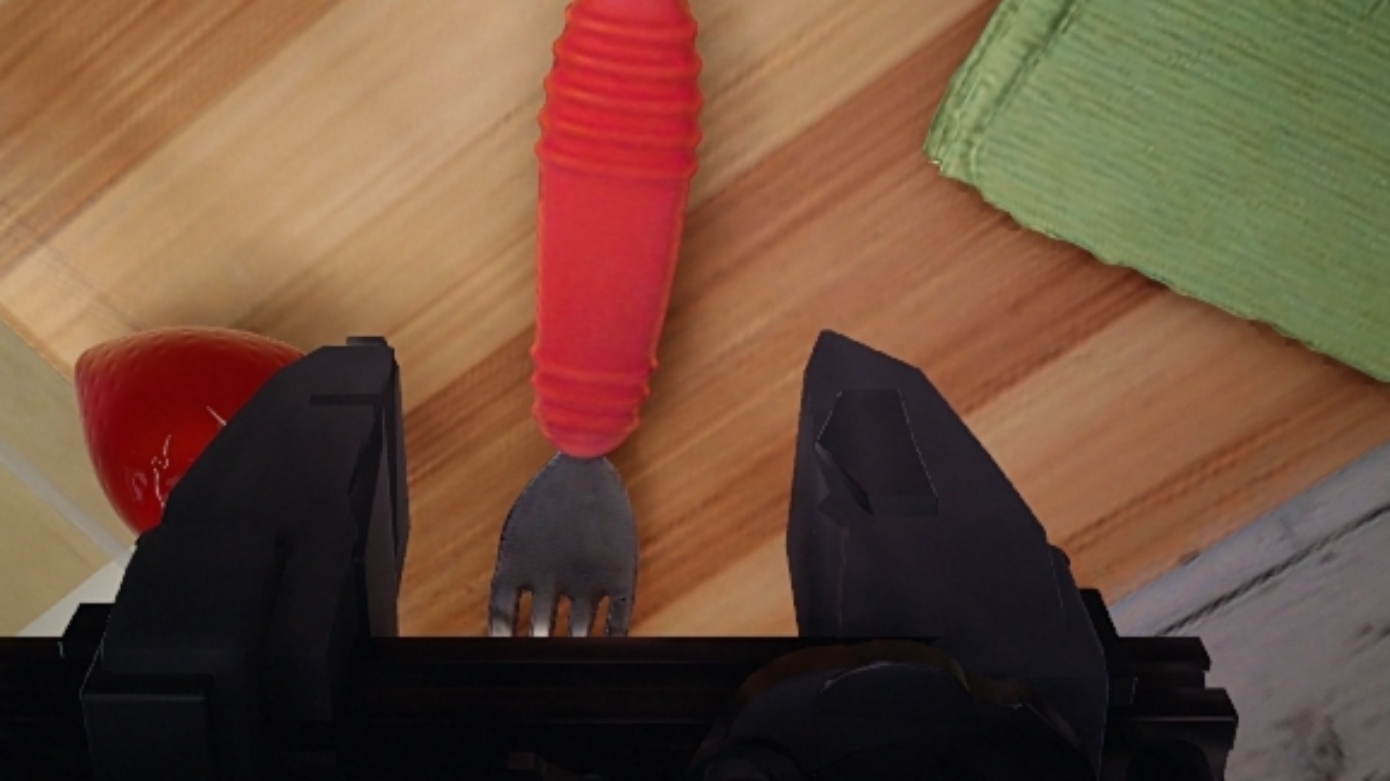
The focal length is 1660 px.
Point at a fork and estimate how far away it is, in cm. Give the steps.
Pixel: (628, 126)
Endpoints: (536, 287), (668, 300)
Size in the image = √((668 - 536)² + (300 - 287)²) = 133 px
Actual size ≈ 2.0 cm
Depth = focal length × actual size / size in the image = 1660 × 2.0 / 133 = 25.0 cm
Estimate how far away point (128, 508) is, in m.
0.24
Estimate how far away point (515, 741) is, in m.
0.12
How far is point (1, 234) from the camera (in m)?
0.26
